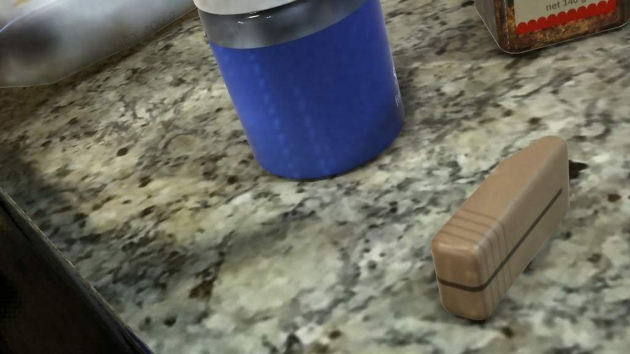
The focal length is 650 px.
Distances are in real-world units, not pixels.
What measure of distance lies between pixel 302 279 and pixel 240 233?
0.038 meters

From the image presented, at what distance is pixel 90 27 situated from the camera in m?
0.382

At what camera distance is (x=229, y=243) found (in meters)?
0.236

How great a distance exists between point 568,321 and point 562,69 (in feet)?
0.420

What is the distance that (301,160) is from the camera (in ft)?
0.806

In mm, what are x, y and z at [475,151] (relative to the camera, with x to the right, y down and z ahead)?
(59, -9, 239)

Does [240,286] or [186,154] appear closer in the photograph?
[240,286]

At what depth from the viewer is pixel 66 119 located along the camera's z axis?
14.04 inches

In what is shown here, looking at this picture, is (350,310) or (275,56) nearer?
(350,310)

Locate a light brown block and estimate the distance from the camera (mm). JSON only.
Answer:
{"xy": [490, 216], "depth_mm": 171}

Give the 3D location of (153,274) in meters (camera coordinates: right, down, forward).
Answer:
(-0.058, 0.035, 0.234)

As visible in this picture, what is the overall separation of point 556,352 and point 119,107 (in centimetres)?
26.2

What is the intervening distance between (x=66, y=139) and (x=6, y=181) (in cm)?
3.6

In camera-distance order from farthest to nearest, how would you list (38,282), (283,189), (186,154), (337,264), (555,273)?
(186,154) → (283,189) → (337,264) → (555,273) → (38,282)

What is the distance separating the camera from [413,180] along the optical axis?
236mm

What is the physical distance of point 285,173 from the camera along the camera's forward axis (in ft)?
0.831

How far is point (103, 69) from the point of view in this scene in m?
0.399

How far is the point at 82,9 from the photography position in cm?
37.6
